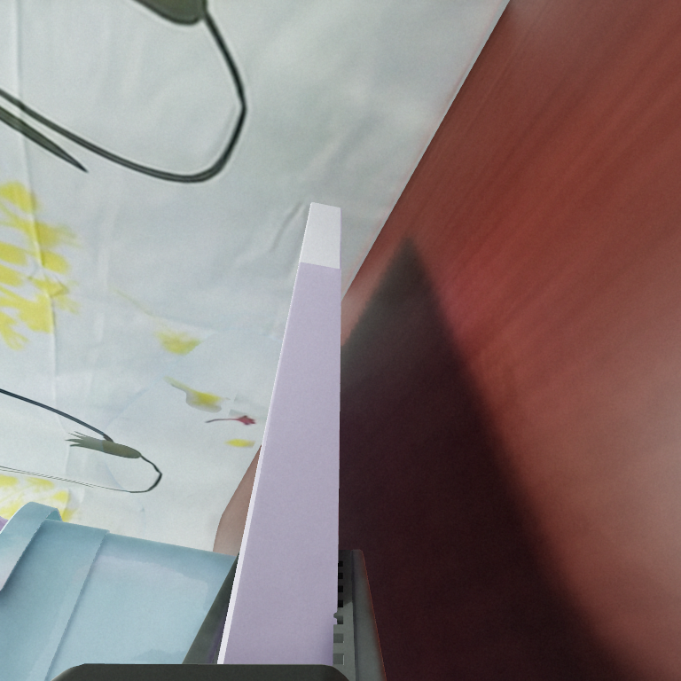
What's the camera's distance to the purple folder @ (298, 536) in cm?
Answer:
8.1
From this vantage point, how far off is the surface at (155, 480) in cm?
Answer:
62.2
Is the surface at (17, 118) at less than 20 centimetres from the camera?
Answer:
No
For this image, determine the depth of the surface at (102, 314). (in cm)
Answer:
38.2
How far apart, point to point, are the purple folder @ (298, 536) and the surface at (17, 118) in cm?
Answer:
34.7
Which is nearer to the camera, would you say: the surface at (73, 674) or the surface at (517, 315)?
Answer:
surface at (73, 674)
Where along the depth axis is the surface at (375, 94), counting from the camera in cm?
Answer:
26.2
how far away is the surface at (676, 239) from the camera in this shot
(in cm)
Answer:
10.2
